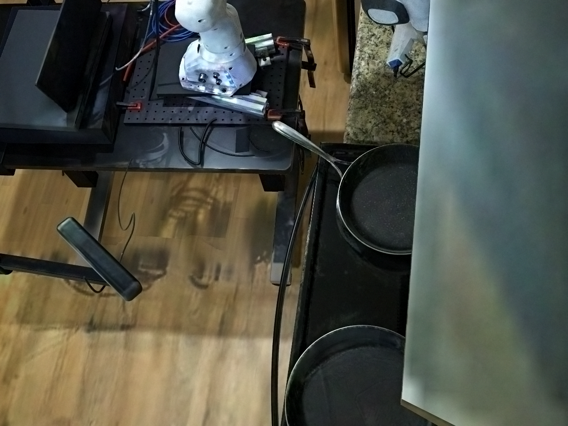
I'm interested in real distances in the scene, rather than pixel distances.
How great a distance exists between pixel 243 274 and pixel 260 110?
2.960 ft

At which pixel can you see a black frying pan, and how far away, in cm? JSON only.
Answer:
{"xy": [379, 177], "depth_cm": 153.3}

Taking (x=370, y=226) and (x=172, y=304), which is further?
(x=172, y=304)

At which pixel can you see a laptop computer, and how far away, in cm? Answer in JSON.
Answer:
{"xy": [62, 69], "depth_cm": 171.4}

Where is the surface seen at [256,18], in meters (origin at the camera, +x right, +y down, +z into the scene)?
(-0.084, -0.598, 2.010)

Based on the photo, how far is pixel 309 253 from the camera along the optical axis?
1.486m

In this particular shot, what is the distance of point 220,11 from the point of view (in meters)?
1.532

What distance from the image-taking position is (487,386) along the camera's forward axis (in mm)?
545

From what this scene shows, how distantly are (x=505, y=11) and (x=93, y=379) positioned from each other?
2.153 meters

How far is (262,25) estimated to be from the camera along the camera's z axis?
1.994m

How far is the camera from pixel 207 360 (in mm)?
2414

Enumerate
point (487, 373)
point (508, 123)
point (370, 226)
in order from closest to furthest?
point (487, 373), point (508, 123), point (370, 226)

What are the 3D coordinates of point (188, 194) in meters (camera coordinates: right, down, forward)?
(-0.396, -0.076, 2.711)

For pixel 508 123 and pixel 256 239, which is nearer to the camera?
pixel 508 123

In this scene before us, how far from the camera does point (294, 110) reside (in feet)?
5.921

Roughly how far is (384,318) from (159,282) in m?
1.351

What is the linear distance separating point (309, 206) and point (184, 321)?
2.187 feet

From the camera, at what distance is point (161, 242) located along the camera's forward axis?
263.5 cm

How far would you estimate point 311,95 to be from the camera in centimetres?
283.5
